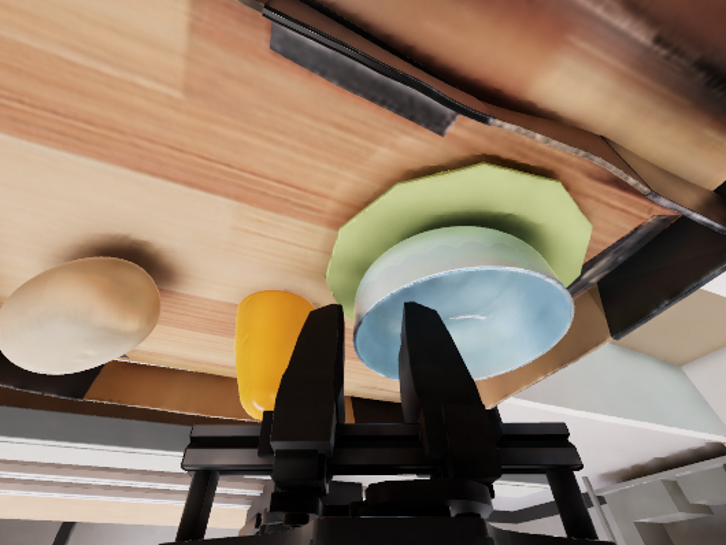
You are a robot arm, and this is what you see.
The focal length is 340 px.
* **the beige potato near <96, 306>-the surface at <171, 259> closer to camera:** beige potato near <96, 306>
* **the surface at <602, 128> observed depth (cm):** 9.9
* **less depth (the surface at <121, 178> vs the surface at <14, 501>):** surface at <121, 178>
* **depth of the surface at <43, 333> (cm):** 10.3
